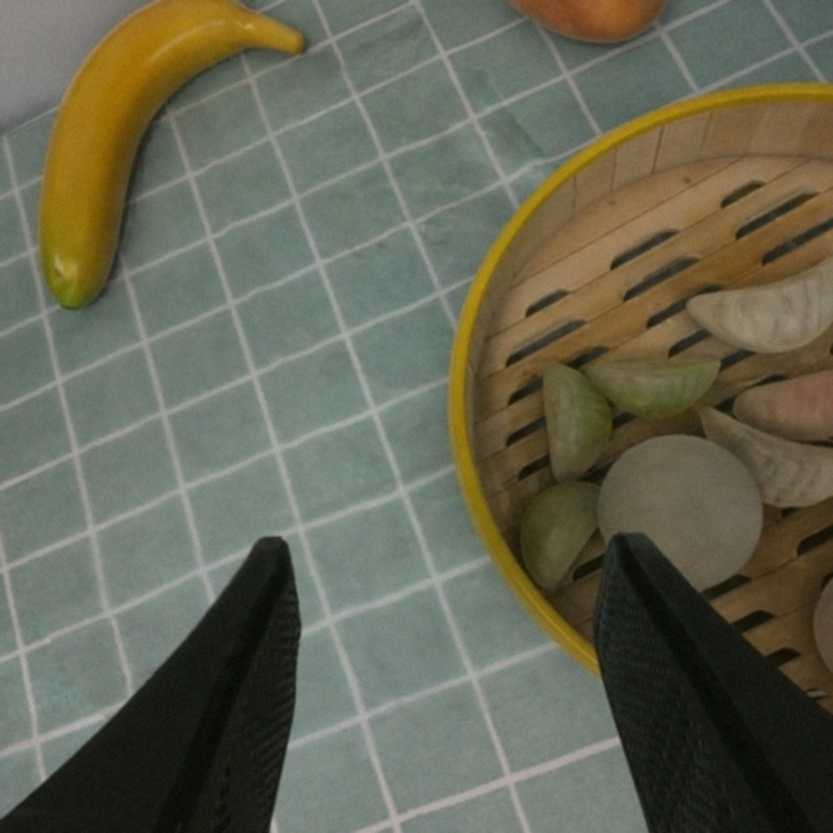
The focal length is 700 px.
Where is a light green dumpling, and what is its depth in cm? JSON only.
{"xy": [563, 385], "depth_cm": 25.1}
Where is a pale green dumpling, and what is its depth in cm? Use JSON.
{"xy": [565, 536], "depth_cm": 24.0}
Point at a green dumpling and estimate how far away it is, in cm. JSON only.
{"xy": [652, 382], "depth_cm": 24.2}
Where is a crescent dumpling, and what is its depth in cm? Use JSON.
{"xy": [791, 298], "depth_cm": 23.3}
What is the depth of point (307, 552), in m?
0.301
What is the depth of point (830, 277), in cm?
23.2
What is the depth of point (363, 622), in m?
0.290
